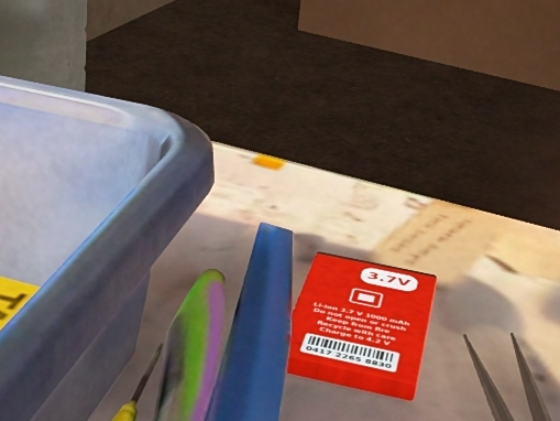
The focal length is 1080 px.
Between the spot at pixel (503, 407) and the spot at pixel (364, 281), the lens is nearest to the spot at pixel (503, 407).
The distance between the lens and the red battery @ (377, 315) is 27.9 centimetres.
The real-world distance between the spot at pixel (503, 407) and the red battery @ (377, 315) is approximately 4.2 centimetres.
